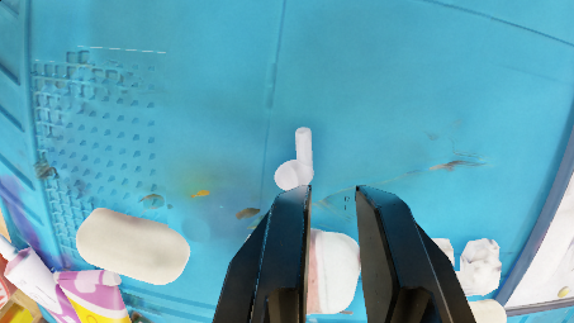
1. How far ahead along the tool axis is the earbud @ (290, 176) from the TCP? Answer in mm.
23 mm
2. Horizontal alignment with point (164, 86) requires moving which way, left or right?
Left
3. I need to point straight at the cream rounded casing @ (484, 272). How much left/right, how much up/down? Answer in mm.
Right 80 mm, down 61 mm
